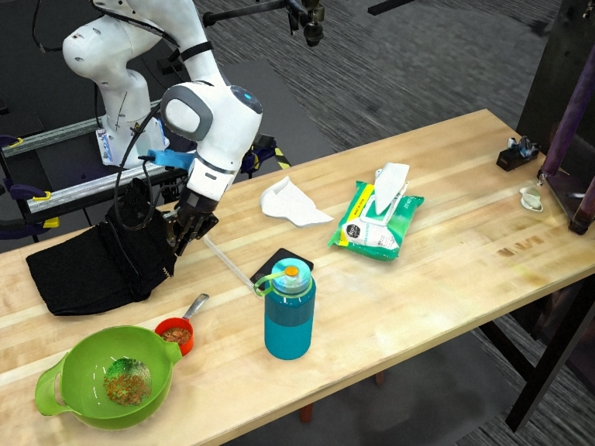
Q: Tell me which of the crumpled white wipe at [283, 207] and point [63, 153] is more distant from the lens.
A: Point [63, 153]
Q: Please identify which of point [133, 180] and the dark purple stand at [562, 186] is nearest the camera.
A: Point [133, 180]
Q: Distance between the dark purple stand at [562, 186] and the green mixing bowl at [91, 371] please
Round it. Write numbers in words.
A: Four feet
Q: Depth of the green mixing bowl at [91, 371] from the viewer? Round it. Write numbers in words.
A: Four feet
Q: Depth of the blue water bottle at [282, 338] from the viewer? Round it. Write numbers in words.
A: Four feet
Q: Depth estimate for point [135, 192], please. Round it. Write numbers in words.
A: Four feet
Q: Which is at less depth: point [79, 274] or point [137, 114]?
A: Point [79, 274]
